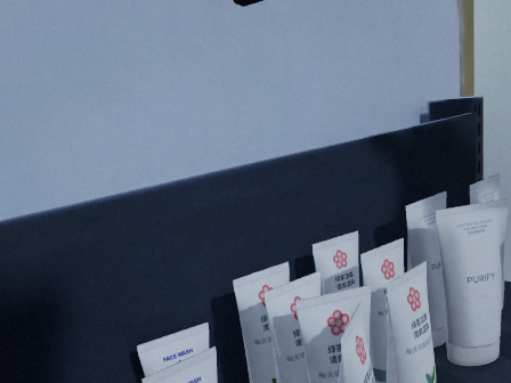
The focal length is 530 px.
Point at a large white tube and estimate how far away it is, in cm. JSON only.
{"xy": [485, 236], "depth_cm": 52.4}
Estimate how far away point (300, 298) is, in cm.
41.2
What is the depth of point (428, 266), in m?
0.566
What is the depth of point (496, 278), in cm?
52.9
